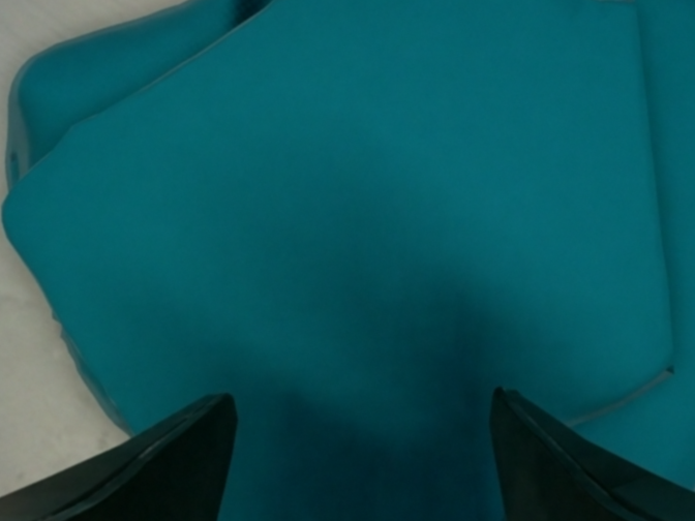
[request] is the spot at pixel [302, 178] on the gripper's right side
1: No
2: Yes
[reply] 1
[request] how far is the spot at pixel [302, 178] in front of gripper along the direction its pointing
1: 7 cm
2: 4 cm
[reply] 1
[request] If the hand keeps moving straight where it points, how far until the fingertips are level with the spot at pixel [162, 241]?
1: 29 cm
2: 17 cm
3: 11 cm
4: 6 cm
[reply] 4
[request] Right or left: which way to slide the gripper toward the spot at pixel [162, 241]?
1: left
2: right
[reply] 1
